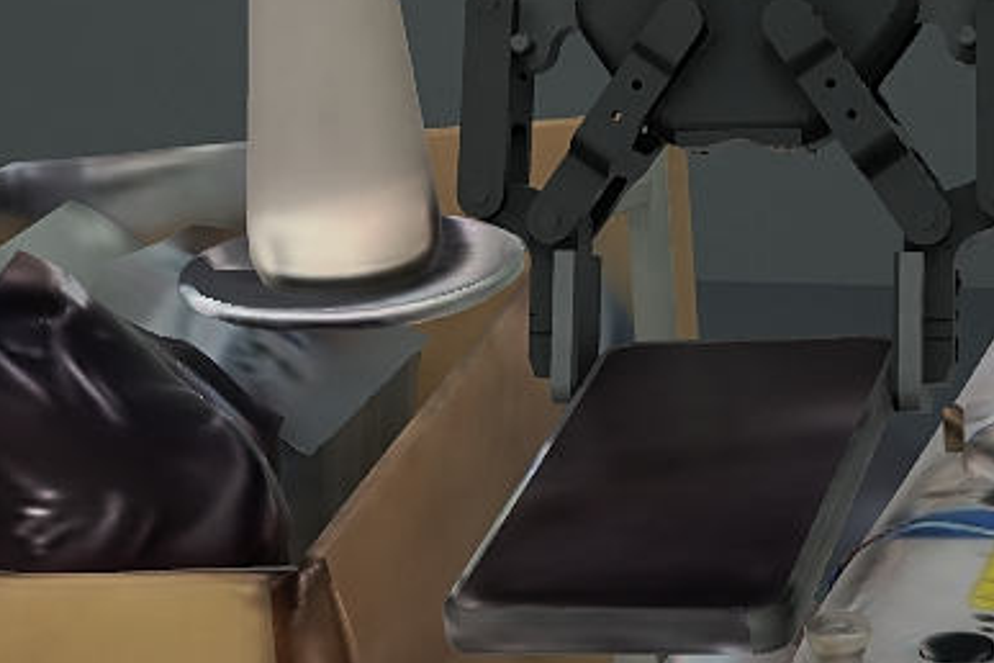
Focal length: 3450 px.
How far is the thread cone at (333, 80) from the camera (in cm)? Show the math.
Real size: about 5.5 cm
Endpoints: (249, 80), (413, 80)
Size in pixels = 413 - 249 = 164 px
Depth = focal length * real size / size in pixels = 3450 * 5.5 / 164 = 115.7 cm
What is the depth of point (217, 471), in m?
1.139
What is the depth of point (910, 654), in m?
0.821
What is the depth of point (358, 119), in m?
1.140
